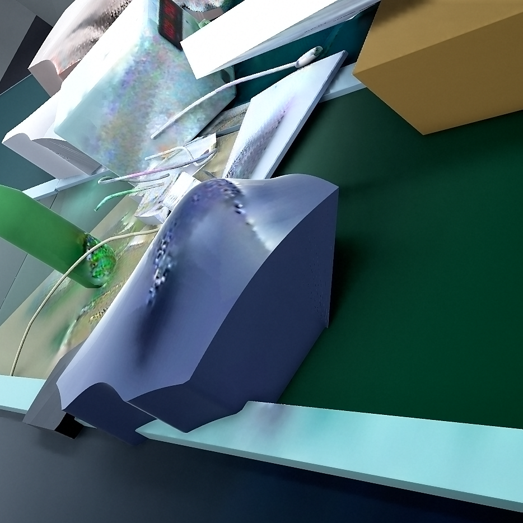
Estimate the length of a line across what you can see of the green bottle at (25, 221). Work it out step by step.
Actual span ≈ 6.5 cm
Opposite edges: (12, 244), (38, 202)
Span in the image = √((38 - 12)² + (244 - 202)²) = 49 px
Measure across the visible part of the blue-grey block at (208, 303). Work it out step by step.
Actual span ≈ 17.6 cm
Opposite edges: (141, 258), (300, 365)
Span in the image = √((300 - 141)² + (365 - 258)²) = 192 px
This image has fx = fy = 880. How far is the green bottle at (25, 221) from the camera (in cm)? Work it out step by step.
Depth = focal length · actual span / span in the image = 880 · 6.5 / 49 = 116.7 cm
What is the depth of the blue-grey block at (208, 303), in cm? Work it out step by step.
Depth = focal length · actual span / span in the image = 880 · 17.6 / 192 = 80.7 cm
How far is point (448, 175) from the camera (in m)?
0.741
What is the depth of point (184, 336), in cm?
75.6
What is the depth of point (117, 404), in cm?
85.7
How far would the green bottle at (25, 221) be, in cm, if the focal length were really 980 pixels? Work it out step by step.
Depth = focal length · actual span / span in the image = 980 · 6.5 / 49 = 130.0 cm
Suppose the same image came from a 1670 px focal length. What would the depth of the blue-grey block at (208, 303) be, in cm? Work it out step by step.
Depth = focal length · actual span / span in the image = 1670 · 17.6 / 192 = 153.1 cm
